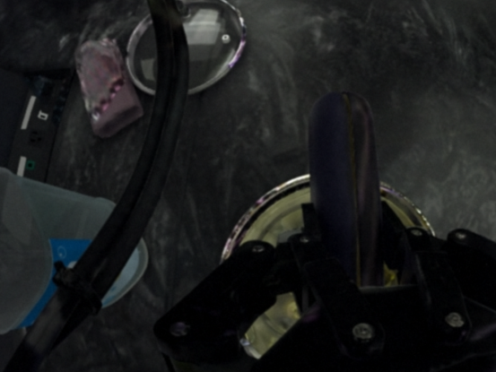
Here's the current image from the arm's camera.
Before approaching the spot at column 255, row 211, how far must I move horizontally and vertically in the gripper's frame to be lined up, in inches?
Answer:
left by 2.2 inches, down by 1.0 inches
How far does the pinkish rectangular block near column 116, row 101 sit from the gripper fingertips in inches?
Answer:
11.9 inches
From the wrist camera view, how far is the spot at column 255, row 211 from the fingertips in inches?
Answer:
3.4 inches
